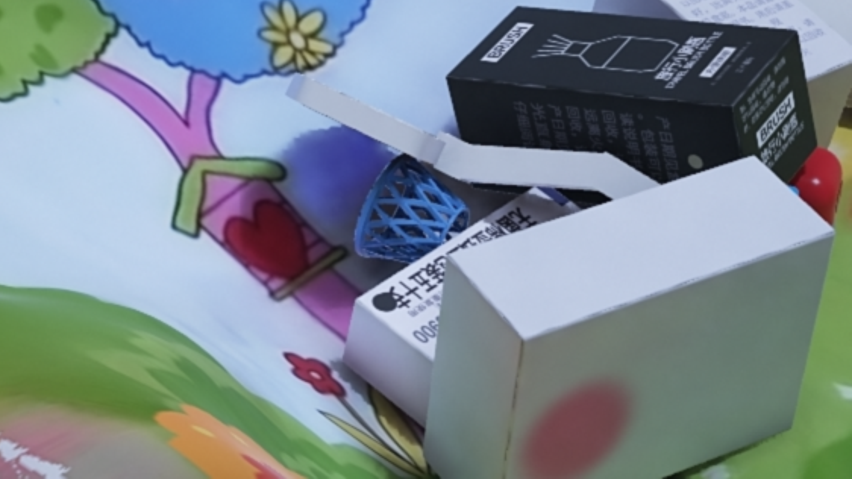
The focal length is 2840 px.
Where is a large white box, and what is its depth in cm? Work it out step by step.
Pixel: (728, 275)
Opposite edges: (427, 407), (826, 278)
Size in the image = sqrt((826 - 427)**2 + (407 - 278)**2) = 419 px
Real size ~ 9.8 cm
Distance = focal length * real size / size in the image = 2840 * 9.8 / 419 = 66.4 cm
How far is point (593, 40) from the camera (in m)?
0.748
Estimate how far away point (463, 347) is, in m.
0.645
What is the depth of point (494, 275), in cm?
63.6
